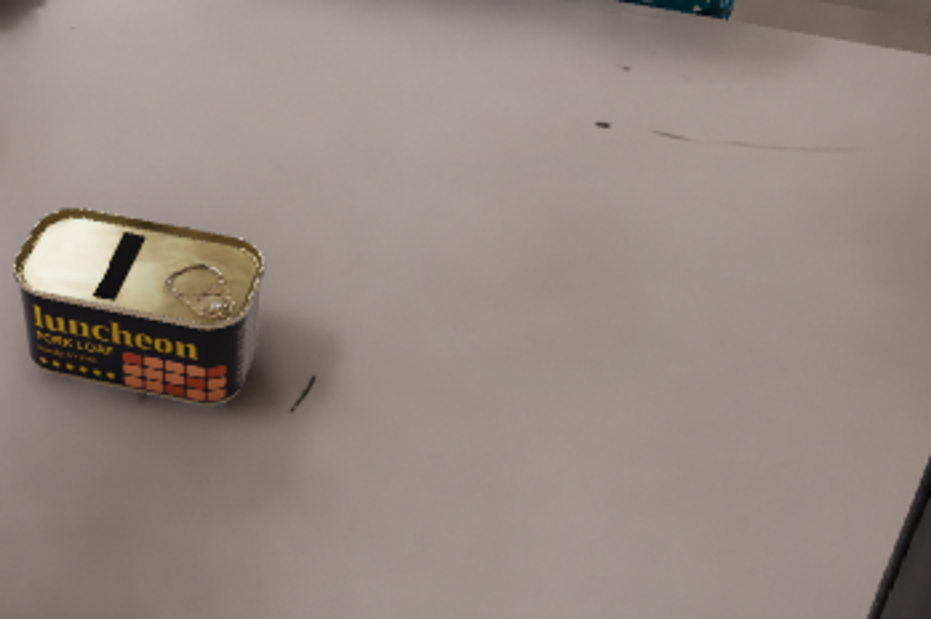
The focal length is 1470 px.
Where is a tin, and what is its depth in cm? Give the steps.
Pixel: (89, 302)
Edges: (16, 282), (258, 328)
Size in pixels = √((258 − 16)² + (328 − 282)²) = 246 px
True size ≈ 10.1 cm
Distance from the camera = focal length × true size / size in pixels = 1470 × 10.1 / 246 = 60.4 cm
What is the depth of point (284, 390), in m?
0.625
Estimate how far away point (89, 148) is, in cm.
74.3
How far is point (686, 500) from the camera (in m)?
0.587
